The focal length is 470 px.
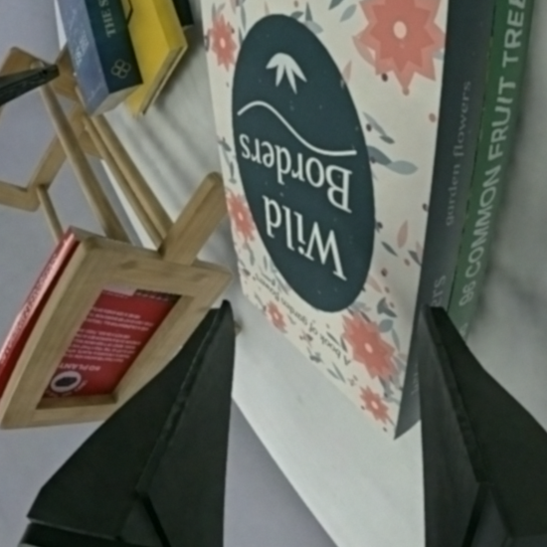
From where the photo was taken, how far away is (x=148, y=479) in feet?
0.26

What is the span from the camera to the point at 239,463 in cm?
66.0

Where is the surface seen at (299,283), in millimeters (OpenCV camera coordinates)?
(12, 5, 210)

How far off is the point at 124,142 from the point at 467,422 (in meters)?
0.59

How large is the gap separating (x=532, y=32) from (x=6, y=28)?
3.194ft

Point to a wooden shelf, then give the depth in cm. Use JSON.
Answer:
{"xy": [208, 281], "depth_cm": 37.4}

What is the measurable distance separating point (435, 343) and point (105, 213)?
27.4 cm

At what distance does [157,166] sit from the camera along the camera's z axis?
1.614 feet

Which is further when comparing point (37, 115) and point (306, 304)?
point (37, 115)

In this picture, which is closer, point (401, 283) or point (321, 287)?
point (401, 283)

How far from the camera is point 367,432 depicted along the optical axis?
1.052 ft

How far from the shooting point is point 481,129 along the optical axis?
0.12m

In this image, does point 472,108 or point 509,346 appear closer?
point 472,108

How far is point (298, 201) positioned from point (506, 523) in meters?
0.14

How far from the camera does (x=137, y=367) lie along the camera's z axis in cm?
40.9

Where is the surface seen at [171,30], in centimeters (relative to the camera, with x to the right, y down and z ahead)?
(-6.6, -14.6, 25.8)

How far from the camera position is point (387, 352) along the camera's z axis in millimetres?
170

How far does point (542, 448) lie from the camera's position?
0.08 m
